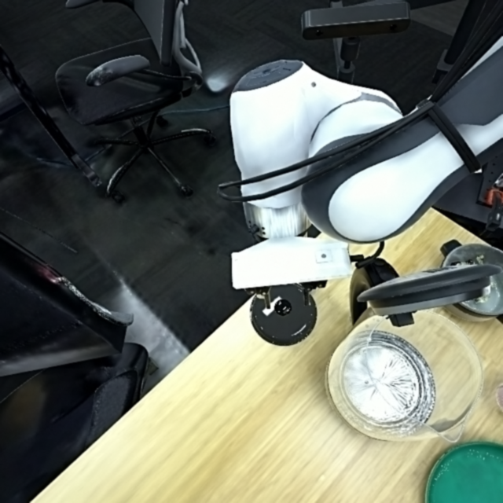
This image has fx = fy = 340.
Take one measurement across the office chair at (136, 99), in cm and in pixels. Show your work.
Actual span ≈ 57.5 cm
Edges: (70, 114), (199, 87)
Apparent span = √((199 − 70)² + (114 − 87)²) = 132 px
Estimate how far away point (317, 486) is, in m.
0.49
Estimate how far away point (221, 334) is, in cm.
61.0
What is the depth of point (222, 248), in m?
1.59
